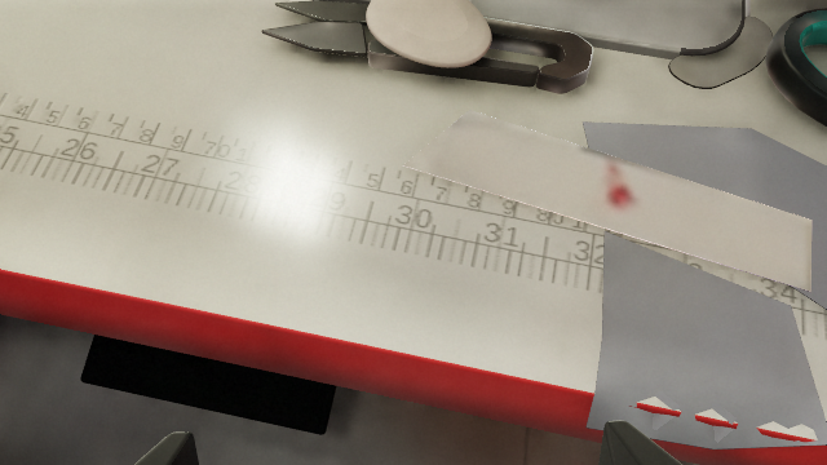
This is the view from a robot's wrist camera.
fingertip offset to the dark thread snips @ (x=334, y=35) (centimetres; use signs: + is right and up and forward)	-2, +2, +16
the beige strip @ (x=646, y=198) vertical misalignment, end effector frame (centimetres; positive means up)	-2
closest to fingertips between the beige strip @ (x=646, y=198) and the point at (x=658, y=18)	beige strip @ (x=646, y=198)
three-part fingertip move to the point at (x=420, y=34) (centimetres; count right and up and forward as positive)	+1, +2, +15
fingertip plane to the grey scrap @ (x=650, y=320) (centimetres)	9
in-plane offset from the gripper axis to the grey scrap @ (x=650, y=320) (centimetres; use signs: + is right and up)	+7, -4
